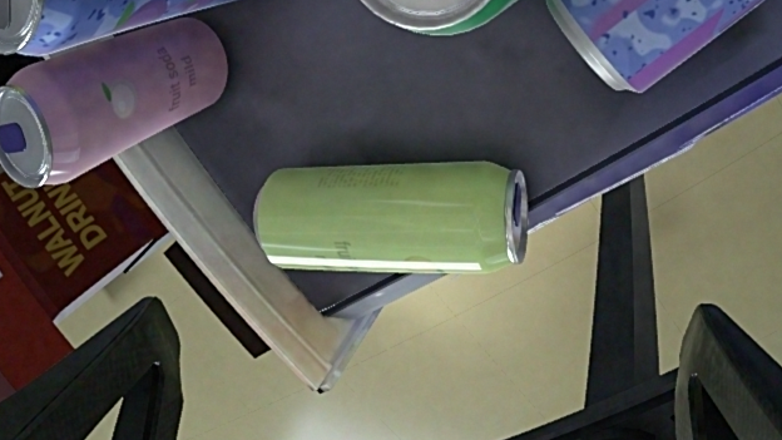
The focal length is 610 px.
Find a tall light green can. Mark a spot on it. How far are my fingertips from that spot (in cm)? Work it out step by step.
Where the fingertips would meet: at (416, 338), depth ≈ 10.2 cm
Tall light green can: at (415, 227), depth ≈ 29.1 cm
Forward = object depth - fingertip depth = 29.1 - 10.2 = 18.9 cm
Right of the fingertips ≈ -1.6 cm
Down from the fingertips ≈ 0.0 cm
Straight-line distance = sqrt(forward^2 + right^2 + down^2) = sqrt(18.9^2 + (-1.6)^2 + 0.0^2) = 19.0 cm
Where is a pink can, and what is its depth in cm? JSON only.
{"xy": [46, 128], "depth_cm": 21.4}
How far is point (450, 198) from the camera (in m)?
0.288
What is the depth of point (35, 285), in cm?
99.1
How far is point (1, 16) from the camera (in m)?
0.170
